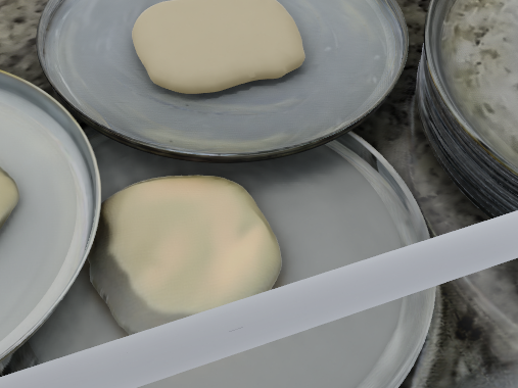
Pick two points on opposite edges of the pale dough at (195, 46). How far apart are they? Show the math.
Physical size ≈ 15.2 cm
Edges: (135, 46), (302, 46)
Size in pixels = 302 - 135 = 167 px
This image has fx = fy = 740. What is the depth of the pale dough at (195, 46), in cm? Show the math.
Distance from the camera = focal length * physical size / size in pixels = 740 * 15.2 / 167 = 67.4 cm
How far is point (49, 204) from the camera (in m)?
0.58
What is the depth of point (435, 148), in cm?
62.1
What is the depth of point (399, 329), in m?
0.55
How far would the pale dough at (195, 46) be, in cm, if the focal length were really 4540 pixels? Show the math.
Distance from the camera = focal length * physical size / size in pixels = 4540 * 15.2 / 167 = 413.2 cm
